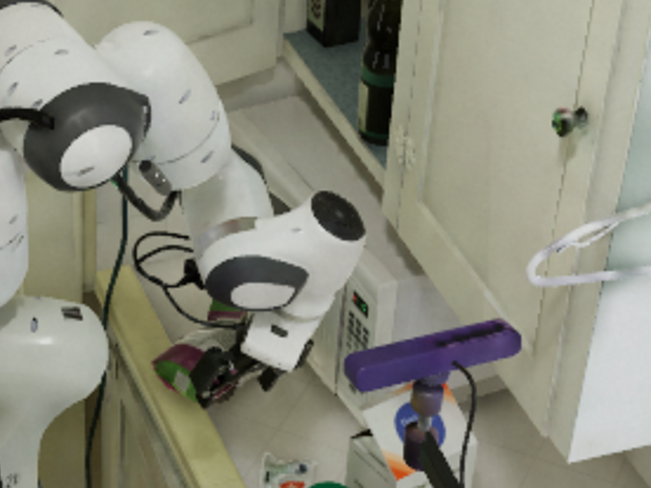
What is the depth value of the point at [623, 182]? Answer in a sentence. The depth is 5.5 ft.
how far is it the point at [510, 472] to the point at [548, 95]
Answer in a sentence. The distance is about 2.4 ft.
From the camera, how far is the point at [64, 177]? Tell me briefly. Somewhere near 5.0 ft.
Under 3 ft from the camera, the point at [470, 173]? No.
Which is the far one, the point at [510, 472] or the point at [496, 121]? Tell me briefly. Looks like the point at [510, 472].
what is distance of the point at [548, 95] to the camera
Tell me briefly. Maybe 5.8 ft.
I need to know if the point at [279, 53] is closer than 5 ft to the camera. No.
